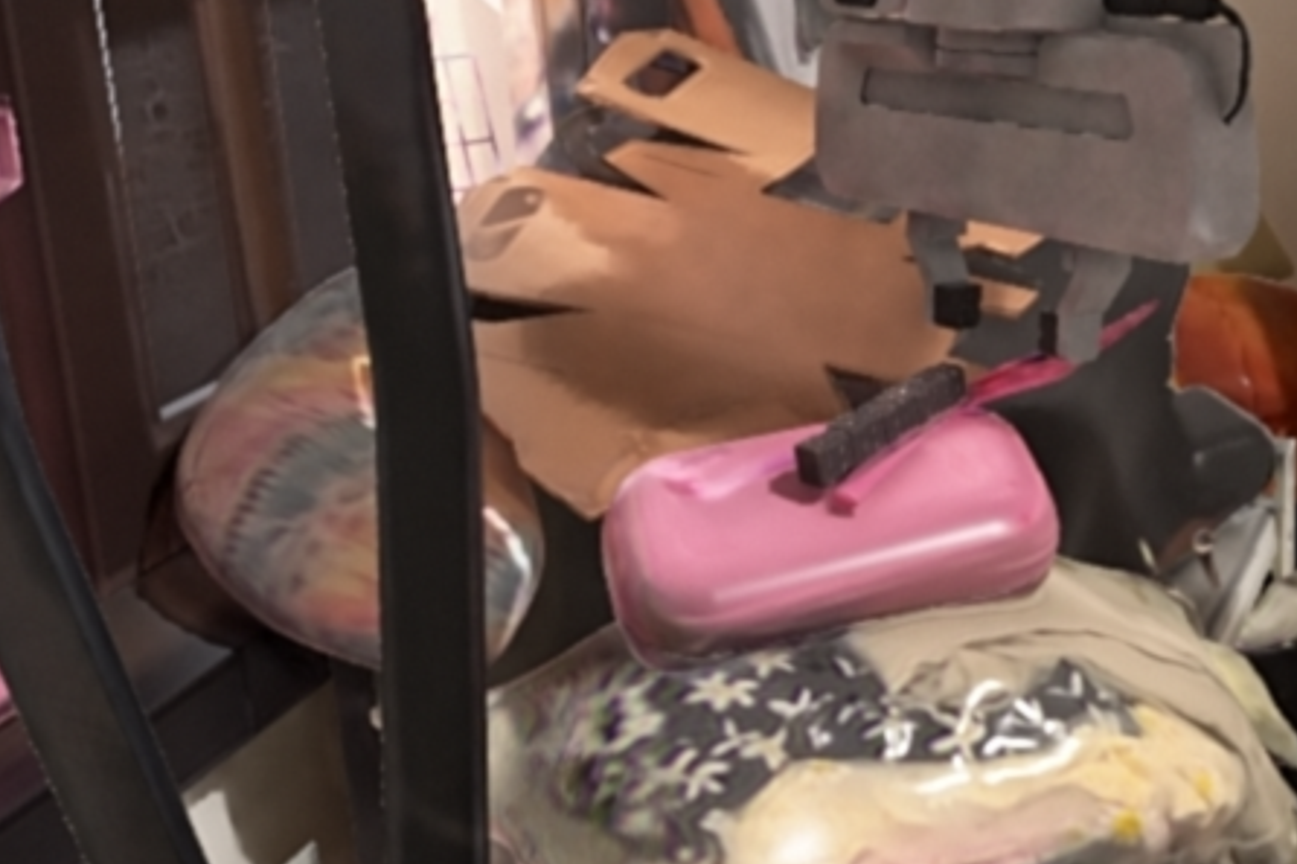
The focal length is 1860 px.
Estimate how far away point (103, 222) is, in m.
0.78
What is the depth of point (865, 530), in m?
0.64
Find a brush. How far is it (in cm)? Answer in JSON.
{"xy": [844, 440], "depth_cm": 64.5}
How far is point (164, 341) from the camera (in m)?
0.83
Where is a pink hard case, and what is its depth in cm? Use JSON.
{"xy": [760, 574], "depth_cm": 62.1}
